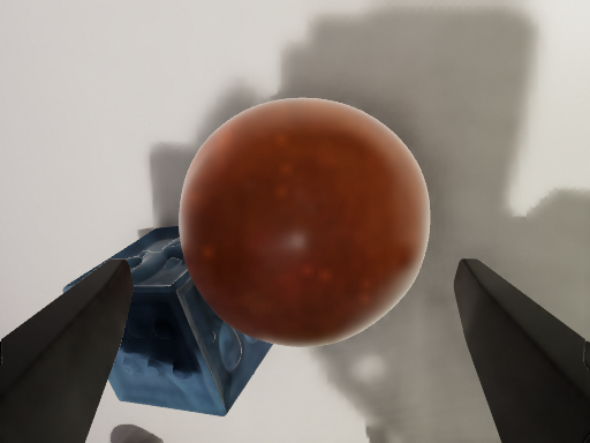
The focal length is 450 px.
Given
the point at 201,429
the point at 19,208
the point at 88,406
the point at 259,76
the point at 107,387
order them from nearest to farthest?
1. the point at 88,406
2. the point at 259,76
3. the point at 19,208
4. the point at 201,429
5. the point at 107,387

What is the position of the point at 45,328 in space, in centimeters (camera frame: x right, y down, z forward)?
(-5.0, 2.1, 8.9)

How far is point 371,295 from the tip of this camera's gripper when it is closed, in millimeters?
23

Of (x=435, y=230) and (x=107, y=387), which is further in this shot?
(x=107, y=387)

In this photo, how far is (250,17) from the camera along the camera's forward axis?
0.491ft

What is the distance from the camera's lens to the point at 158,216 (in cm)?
20.6

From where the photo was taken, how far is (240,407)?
0.795ft

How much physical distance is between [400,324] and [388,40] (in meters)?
0.11

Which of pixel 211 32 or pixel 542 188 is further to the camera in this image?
pixel 211 32

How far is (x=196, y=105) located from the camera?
173 mm

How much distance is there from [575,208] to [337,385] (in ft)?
0.41

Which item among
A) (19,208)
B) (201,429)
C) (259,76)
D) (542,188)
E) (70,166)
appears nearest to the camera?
(542,188)

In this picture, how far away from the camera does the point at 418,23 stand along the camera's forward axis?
0.13m

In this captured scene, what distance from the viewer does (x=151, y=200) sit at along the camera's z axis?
0.20 meters

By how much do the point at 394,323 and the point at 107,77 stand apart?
6.07 inches

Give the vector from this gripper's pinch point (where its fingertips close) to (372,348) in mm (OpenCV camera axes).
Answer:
(33, 40, 69)

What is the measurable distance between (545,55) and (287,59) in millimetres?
77

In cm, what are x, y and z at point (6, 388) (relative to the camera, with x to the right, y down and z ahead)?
(-4.8, 2.8, 7.4)

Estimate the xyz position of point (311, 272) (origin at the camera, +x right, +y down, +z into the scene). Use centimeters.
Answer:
(0.4, 1.1, 9.9)

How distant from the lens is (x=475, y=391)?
0.18 metres

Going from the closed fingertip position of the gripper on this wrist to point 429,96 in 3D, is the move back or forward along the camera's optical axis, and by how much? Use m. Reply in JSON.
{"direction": "forward", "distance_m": 0.018}

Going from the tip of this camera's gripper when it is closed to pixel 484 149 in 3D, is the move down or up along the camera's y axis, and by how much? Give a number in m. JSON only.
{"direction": "up", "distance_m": 0.036}

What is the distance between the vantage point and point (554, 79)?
0.403 feet

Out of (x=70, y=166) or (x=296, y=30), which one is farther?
(x=70, y=166)

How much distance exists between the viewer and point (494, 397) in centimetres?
10.0

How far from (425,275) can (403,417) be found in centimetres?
7.5

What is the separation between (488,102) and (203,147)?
0.08 metres
